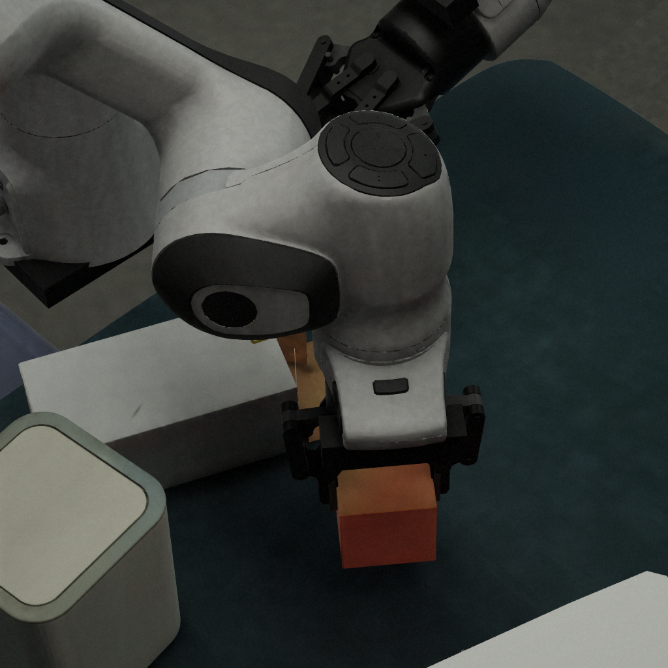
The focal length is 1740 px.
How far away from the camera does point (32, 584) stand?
114.1cm

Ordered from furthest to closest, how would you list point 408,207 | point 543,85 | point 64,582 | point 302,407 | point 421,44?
point 543,85, point 302,407, point 421,44, point 64,582, point 408,207

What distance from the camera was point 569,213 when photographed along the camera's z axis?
5.140 ft

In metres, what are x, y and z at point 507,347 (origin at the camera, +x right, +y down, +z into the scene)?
(0.146, 0.011, 1.469)

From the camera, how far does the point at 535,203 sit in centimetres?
157.6

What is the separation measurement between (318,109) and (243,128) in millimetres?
267

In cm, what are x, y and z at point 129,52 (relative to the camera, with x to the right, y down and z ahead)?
(-12.0, -16.6, 102.6)

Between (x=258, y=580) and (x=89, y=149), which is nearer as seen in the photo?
(x=258, y=580)

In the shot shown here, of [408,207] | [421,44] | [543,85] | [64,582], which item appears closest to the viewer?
[408,207]

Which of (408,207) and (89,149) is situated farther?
(89,149)

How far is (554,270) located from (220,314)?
1.867ft

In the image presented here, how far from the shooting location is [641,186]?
158.7cm

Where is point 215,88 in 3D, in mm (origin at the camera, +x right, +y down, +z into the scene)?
(-72, -149, 1059)

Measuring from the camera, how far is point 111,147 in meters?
1.450

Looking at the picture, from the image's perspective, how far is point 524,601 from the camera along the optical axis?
4.296 feet

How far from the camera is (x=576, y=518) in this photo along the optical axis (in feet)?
4.449

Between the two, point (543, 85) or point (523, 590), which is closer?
point (523, 590)

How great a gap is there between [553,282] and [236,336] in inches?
21.46

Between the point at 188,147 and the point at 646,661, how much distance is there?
942mm

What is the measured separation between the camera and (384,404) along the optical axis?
105.6cm

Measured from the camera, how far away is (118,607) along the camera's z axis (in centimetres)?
118.7

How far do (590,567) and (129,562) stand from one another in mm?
370

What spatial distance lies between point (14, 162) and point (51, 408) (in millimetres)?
243
